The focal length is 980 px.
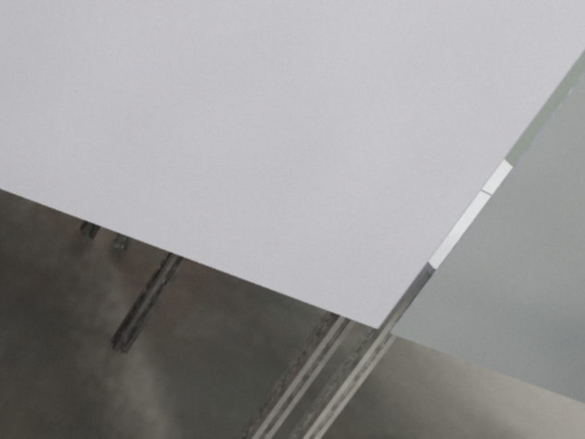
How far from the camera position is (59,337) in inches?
92.15

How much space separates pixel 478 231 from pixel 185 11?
0.669 meters

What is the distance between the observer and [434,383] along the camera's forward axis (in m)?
3.446

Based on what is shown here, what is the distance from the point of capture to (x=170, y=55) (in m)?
1.339

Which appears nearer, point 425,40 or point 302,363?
point 425,40

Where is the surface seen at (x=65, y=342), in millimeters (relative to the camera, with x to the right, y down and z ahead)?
(-541, 293, 2337)

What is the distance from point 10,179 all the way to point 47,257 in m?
1.309

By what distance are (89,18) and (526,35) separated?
0.665m

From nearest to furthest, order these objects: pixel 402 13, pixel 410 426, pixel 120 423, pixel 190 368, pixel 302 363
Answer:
pixel 402 13 < pixel 302 363 < pixel 120 423 < pixel 190 368 < pixel 410 426

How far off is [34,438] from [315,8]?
110.5 cm

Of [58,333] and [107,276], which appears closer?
[58,333]

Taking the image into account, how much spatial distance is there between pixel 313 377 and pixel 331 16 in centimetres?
70.8

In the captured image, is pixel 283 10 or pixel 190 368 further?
pixel 190 368

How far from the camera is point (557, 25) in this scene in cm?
151.4

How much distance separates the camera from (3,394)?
204.1 centimetres

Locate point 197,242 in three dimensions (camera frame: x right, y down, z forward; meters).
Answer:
(-0.146, 0.036, 1.514)

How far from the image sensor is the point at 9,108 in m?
1.306

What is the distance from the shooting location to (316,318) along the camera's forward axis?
131.22 inches

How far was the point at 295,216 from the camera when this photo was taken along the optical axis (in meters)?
1.547

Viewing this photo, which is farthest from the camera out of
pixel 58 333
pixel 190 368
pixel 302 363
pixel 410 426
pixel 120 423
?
pixel 410 426

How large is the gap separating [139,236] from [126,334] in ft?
3.263

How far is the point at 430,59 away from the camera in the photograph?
1.474 meters

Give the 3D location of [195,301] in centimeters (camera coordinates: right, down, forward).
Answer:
(-29.0, 24.3, 291.7)
